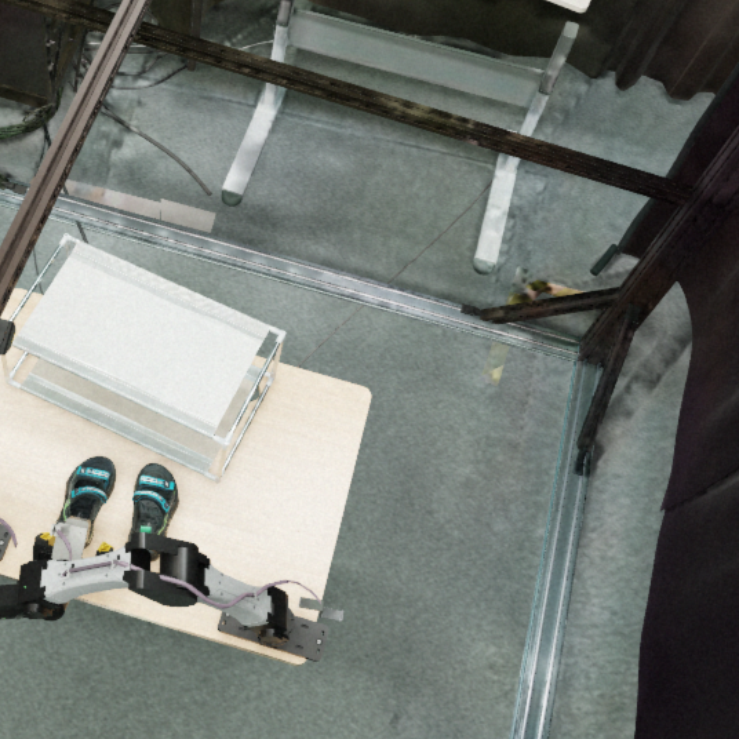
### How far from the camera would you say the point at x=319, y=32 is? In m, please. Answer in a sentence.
It's roughly 3.31 meters from the lens.

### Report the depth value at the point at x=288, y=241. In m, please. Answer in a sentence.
I'd estimate 3.31 meters.

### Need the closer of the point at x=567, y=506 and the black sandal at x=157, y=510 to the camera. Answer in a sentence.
The nearer one is the black sandal at x=157, y=510.

